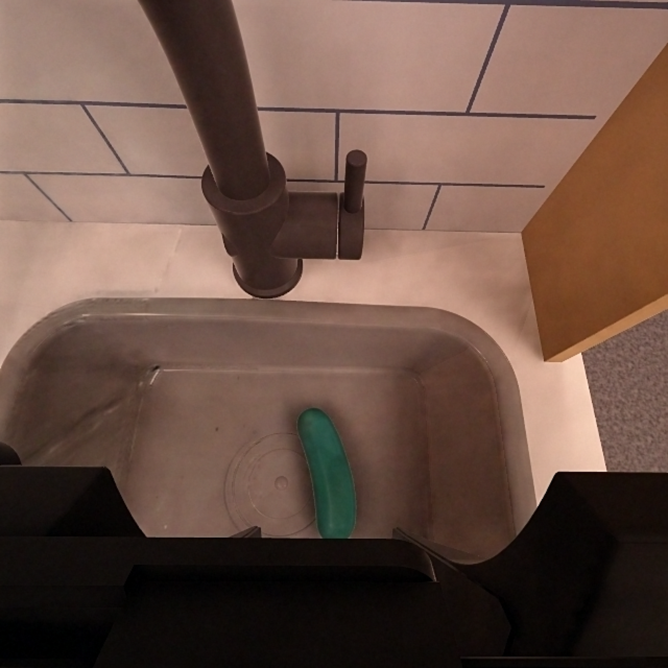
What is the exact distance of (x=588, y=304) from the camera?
15.8 centimetres

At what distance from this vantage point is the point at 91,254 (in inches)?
8.24

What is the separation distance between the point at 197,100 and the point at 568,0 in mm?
111

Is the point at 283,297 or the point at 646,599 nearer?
the point at 646,599

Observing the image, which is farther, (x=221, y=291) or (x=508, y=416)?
(x=221, y=291)

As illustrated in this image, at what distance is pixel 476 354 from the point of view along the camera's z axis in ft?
0.616

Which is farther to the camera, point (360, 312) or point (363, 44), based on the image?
point (360, 312)

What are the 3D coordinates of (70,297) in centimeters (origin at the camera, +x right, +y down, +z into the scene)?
(-13.6, -1.9, 20.0)

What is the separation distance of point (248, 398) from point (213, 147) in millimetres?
161

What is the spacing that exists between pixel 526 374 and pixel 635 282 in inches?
2.63

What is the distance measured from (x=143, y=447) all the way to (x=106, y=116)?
0.177 meters

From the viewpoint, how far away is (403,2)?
0.375ft

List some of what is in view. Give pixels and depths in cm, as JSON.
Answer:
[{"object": "tap lever", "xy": [354, 158], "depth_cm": 13.4}]

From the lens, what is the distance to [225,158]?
12.3 centimetres

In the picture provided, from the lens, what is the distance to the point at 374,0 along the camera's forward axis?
0.114 meters

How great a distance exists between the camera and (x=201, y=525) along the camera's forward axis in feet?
0.723

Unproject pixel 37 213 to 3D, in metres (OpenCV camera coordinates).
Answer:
(-0.162, -0.066, 0.210)

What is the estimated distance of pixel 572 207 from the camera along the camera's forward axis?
17.0cm
